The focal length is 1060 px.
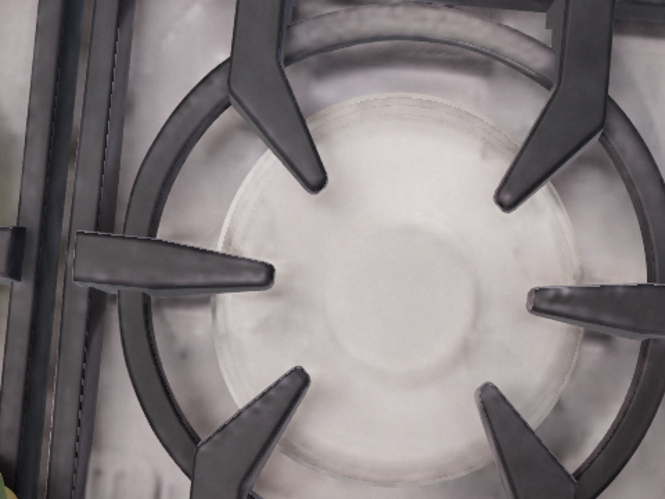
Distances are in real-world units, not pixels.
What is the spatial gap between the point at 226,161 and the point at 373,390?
0.057 metres

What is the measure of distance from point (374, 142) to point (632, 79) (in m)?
0.058

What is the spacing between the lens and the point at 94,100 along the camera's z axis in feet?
0.709

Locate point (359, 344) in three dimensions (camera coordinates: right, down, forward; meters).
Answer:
(0.005, 0.019, 0.215)

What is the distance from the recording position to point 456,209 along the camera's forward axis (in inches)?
8.55

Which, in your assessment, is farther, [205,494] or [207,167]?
[207,167]

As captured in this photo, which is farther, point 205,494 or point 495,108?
point 495,108

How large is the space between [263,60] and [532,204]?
2.45 inches

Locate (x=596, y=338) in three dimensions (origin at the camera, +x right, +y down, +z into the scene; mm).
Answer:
(56, 19, 223)

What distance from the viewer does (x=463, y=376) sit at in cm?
21.6

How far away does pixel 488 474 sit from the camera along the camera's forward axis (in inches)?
8.76

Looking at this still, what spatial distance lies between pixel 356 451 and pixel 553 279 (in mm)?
54

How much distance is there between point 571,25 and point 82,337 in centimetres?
11.5

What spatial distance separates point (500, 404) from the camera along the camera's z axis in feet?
0.670

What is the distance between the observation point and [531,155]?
20.5 cm

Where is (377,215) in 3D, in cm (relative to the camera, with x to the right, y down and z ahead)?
(0.9, -0.7, 21.7)

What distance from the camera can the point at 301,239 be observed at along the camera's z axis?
21.7cm

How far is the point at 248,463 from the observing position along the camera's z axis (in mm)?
204

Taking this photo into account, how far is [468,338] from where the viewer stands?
216 millimetres

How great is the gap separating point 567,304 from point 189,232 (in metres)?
0.080
